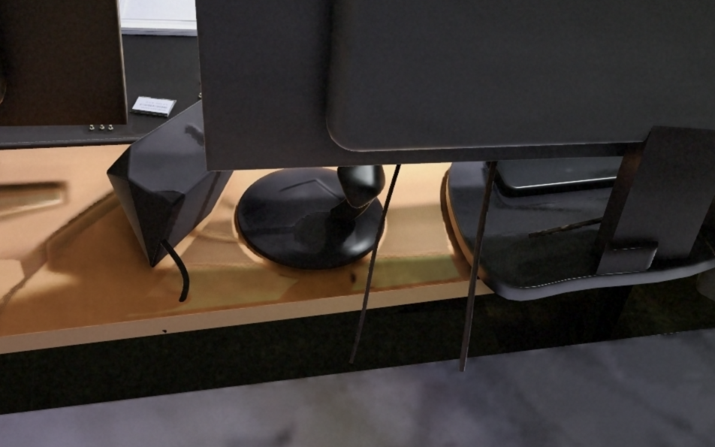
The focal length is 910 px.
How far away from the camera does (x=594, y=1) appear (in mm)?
457

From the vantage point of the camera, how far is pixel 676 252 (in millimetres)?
615

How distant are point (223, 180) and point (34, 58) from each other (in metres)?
0.148

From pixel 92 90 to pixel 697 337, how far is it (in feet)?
1.480

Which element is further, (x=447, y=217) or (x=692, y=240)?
(x=447, y=217)

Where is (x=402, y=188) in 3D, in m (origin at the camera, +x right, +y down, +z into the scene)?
(0.034, -0.026, 0.683)

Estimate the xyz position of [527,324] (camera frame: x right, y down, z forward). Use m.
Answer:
(0.292, 0.173, 1.553)

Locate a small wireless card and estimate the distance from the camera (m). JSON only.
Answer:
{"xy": [158, 104], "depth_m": 0.729}

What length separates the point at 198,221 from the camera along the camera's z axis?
63.3 cm

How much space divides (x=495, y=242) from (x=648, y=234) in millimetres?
101

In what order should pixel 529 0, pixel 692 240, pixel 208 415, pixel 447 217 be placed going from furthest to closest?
1. pixel 447 217
2. pixel 692 240
3. pixel 208 415
4. pixel 529 0

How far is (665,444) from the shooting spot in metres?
0.577

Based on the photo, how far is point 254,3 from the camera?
45.8 centimetres

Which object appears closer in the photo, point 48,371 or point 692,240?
point 692,240

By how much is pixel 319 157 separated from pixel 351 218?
88 millimetres

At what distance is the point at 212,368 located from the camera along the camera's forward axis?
1.438m

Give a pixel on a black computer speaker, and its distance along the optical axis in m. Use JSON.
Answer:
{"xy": [166, 192], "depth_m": 0.570}

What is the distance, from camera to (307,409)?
0.579 metres

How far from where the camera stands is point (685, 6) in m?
0.467
